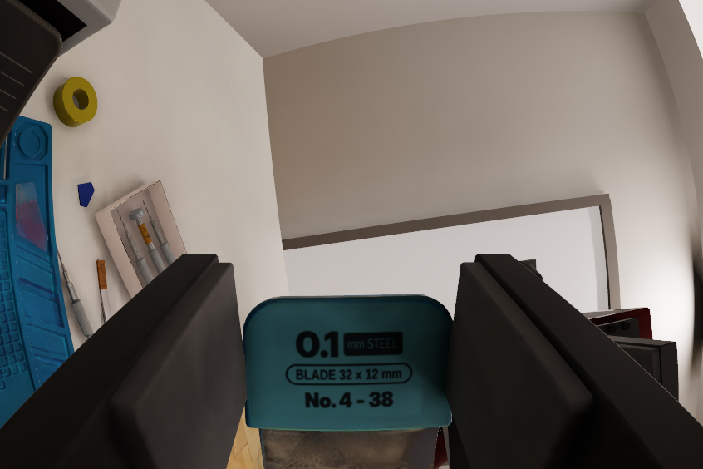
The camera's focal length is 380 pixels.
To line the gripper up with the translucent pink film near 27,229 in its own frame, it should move 26 centimetres to the left and 3 centimetres down.
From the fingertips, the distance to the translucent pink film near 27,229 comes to 31 centimetres.
